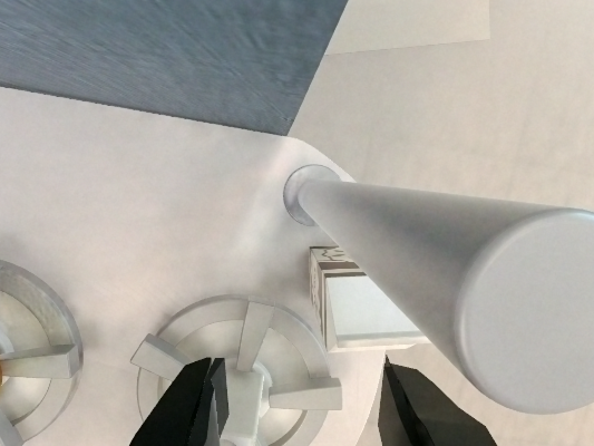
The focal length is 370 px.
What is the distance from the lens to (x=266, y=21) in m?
0.063

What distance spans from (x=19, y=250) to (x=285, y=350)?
0.185 meters

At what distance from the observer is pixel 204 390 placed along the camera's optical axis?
0.103 metres

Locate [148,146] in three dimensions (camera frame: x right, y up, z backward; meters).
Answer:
(-0.094, 0.048, -0.229)

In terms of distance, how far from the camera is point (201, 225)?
0.780 feet

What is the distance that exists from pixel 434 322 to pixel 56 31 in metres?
0.107

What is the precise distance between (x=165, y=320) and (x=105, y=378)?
5.8cm

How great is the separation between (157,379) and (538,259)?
255 mm

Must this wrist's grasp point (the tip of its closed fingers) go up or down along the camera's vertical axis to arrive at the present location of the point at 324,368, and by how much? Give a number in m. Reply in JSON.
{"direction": "down", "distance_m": 0.045}

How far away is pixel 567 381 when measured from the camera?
39mm

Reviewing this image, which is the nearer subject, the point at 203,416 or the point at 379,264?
the point at 379,264

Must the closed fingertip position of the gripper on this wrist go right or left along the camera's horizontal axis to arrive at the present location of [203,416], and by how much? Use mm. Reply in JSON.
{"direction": "left", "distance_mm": 26}

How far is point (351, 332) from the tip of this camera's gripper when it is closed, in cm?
3.2

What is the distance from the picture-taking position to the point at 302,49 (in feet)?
0.241

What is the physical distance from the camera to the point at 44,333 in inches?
9.39

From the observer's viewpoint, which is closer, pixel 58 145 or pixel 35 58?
pixel 35 58

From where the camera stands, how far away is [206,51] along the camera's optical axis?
0.085 meters

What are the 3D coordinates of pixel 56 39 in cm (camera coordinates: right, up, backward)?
(-6.4, 4.9, -9.7)

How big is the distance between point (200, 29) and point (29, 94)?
0.210 metres

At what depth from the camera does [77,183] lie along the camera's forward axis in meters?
0.229

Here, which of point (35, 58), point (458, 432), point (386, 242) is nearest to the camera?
point (386, 242)

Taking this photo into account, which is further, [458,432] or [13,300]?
[13,300]

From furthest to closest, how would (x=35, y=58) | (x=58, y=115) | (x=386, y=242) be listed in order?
(x=58, y=115) → (x=35, y=58) → (x=386, y=242)

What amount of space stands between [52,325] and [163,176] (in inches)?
4.64

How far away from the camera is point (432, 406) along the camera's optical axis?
0.321ft

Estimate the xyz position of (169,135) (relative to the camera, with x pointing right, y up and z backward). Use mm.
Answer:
(-80, 55, -229)

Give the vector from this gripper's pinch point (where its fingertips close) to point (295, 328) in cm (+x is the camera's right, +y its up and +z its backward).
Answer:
(-0.3, -1.6, -11.7)
